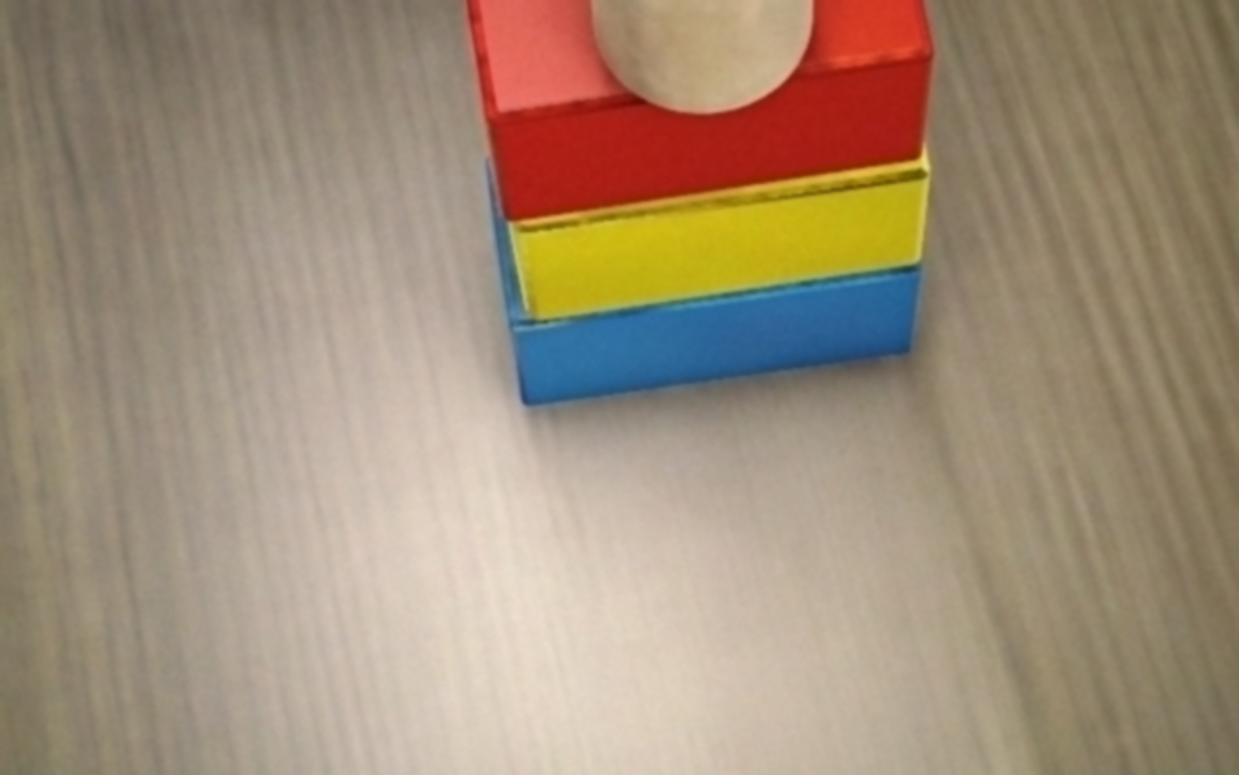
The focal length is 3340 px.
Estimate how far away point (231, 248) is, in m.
0.533
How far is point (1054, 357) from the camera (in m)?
0.521
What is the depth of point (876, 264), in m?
0.491
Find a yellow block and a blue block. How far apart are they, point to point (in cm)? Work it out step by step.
Yellow block: at (856, 219), depth ≈ 47.8 cm
Blue block: at (546, 371), depth ≈ 50.8 cm
Offset in the image plane ≈ 5.0 cm
Depth offset = 50.8 − 47.8 = 3.0 cm
Total distance = √(offset in the image plane² + depth offset²) = √(5.0² + 3.0²) = 5.8 cm
